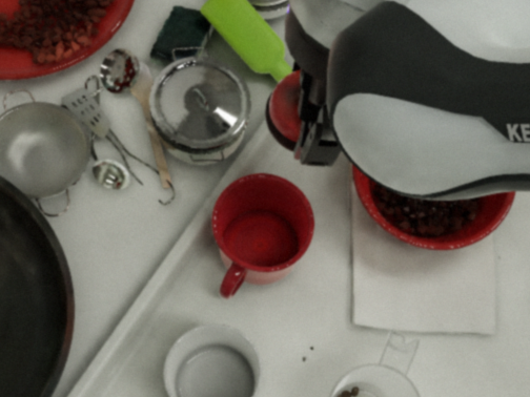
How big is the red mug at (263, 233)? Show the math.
Actual size ≈ 10.9 cm
Edge pixels: (257, 173), (269, 284)
Size in the image = √((269 - 257)² + (284 - 173)²) = 112 px
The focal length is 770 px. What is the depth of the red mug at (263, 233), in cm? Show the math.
Depth = focal length · actual size / size in the image = 770 · 10.9 / 112 = 74.9 cm
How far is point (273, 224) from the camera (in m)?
0.768
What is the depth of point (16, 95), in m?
0.771
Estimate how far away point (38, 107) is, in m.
0.733
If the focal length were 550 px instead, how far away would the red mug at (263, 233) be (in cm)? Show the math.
Depth = focal length · actual size / size in the image = 550 · 10.9 / 112 = 53.5 cm
